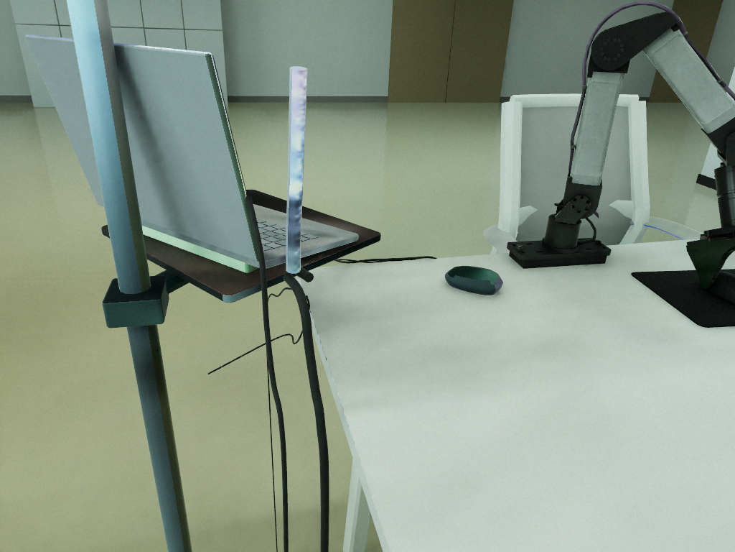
camera to the spot at pixel (354, 359) distance pls
(in m) Reply in plain English.
Answer:
That's 0.75m.
What distance is the spot at pixel (246, 459) from the camera at? (in m) Reply in plain English.
Answer:
Maybe 1.55m.
Camera-to-spot at pixel (311, 519) range? (in m) Reply in plain English.
Answer:
That's 1.38m.
Tell me the distance from the viewpoint to the spot at pixel (504, 348). (in m) Reply in plain English.
Answer:
Close to 0.79m.
I need the depth offset of the spot at pixel (51, 466) relative to the spot at pixel (621, 542), please. (in m) Reply in plain English.
Answer:
by 1.00m
Q: distance between the spot at pixel (51, 466) and the spot at pixel (504, 348)? (in m) Reply in plain English.
Answer:
~1.36m
